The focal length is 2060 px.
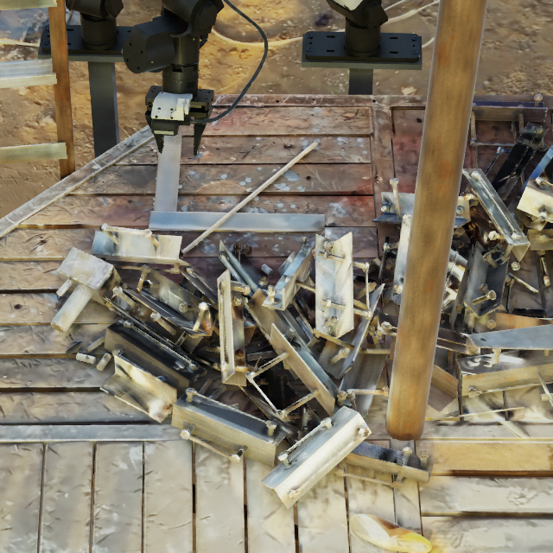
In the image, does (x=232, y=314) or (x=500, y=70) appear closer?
(x=232, y=314)

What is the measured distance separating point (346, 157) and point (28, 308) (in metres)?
0.610

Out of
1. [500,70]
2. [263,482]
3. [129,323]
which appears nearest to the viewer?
[263,482]

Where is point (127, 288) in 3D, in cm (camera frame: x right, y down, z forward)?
(-22.8, 1.8, 316.0)

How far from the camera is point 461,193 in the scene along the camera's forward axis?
10.720 ft

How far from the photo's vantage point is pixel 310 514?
9.479 ft

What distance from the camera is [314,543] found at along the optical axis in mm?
2853

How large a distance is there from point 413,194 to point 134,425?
61.4 centimetres

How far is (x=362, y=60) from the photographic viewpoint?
3591 mm

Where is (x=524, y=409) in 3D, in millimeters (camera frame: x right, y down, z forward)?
(365, 196, 3043)

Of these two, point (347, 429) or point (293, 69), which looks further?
point (293, 69)

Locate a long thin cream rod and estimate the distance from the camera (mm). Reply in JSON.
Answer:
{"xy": [266, 183], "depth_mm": 3371}

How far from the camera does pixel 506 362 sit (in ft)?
10.015

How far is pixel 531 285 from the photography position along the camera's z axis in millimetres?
3224

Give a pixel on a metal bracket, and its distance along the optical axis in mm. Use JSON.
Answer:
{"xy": [229, 371], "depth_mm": 2995}

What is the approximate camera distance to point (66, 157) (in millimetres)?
3363

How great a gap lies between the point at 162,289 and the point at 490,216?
532 mm

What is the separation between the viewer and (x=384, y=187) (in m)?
3.375

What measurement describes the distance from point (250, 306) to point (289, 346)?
158 mm
